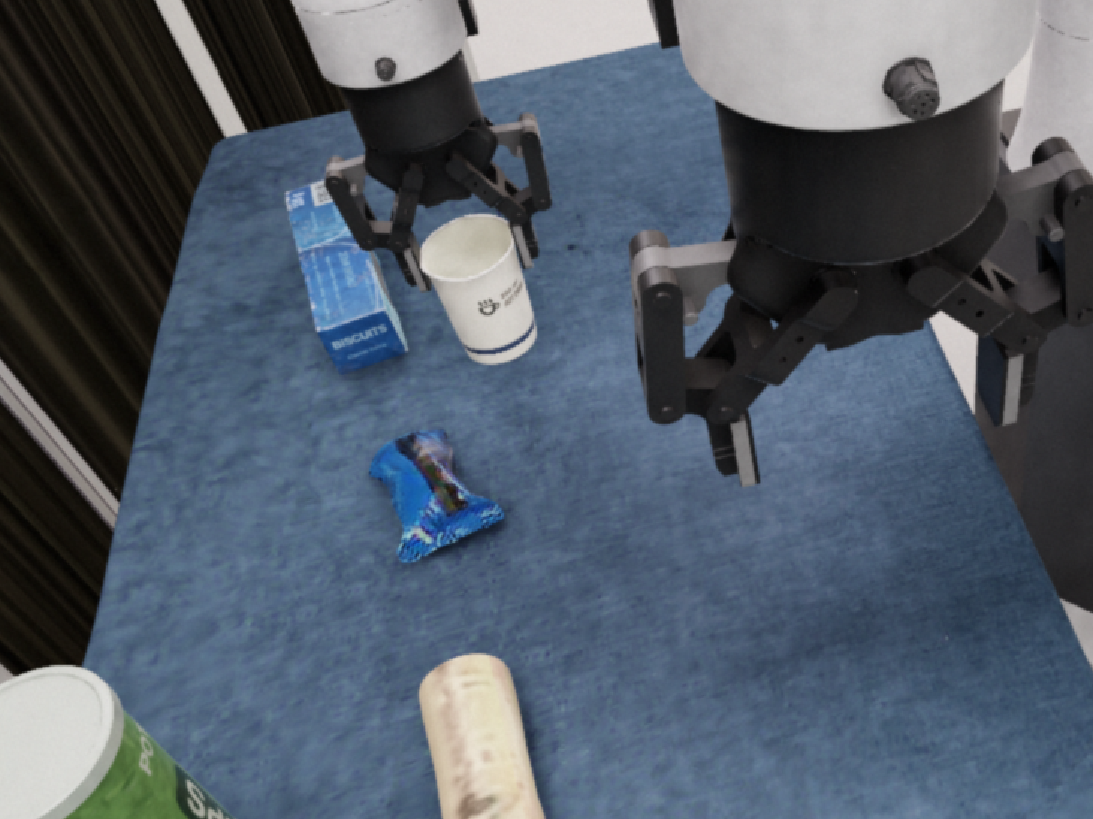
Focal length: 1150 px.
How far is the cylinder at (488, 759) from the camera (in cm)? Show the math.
Physical size ≈ 5.0 cm
Edges: (435, 772), (527, 751)
Apparent size = √((527 − 435)² + (772 − 751)²) = 94 px
Distance = focal length × physical size ÷ apparent size = 1150 × 5.0 ÷ 94 = 61.2 cm
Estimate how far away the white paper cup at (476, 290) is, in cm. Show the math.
Physical size ≈ 10.6 cm
Edges: (457, 218), (496, 364)
Apparent size = √((496 − 457)² + (364 − 218)²) = 151 px
Distance = focal length × physical size ÷ apparent size = 1150 × 10.6 ÷ 151 = 80.7 cm
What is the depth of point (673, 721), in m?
0.67
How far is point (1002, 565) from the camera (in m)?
0.71
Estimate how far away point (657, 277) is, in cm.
32.3
